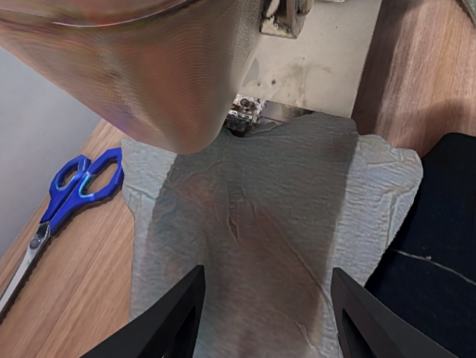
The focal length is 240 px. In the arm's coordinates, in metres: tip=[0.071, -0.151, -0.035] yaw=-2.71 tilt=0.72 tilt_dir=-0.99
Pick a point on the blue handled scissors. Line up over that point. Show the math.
Blue handled scissors: at (64, 198)
Going straight down, the gripper lands at: (277, 269)
Error right in the picture ≈ -0.239 m
Error up in the picture ≈ 0.063 m
Picture right, in the arm's axes = (cos(yaw), sin(yaw)) = (cos(-2.71), sin(-2.71)) = (-0.908, -0.418)
Picture up, in the arm's axes = (-sin(yaw), cos(yaw)) = (0.418, -0.908)
Move = error right · picture right + error up · picture up = -0.239 · (-0.908, -0.418) + 0.063 · (0.418, -0.908) = (0.243, 0.043) m
New position = tip + move = (0.071, -0.151) + (0.243, 0.043) = (0.314, -0.108) m
Length of the move = √(0.243² + 0.043²) = 0.247 m
Lined up already (within 0.02 m)? 0.247 ≥ 0.02, so no
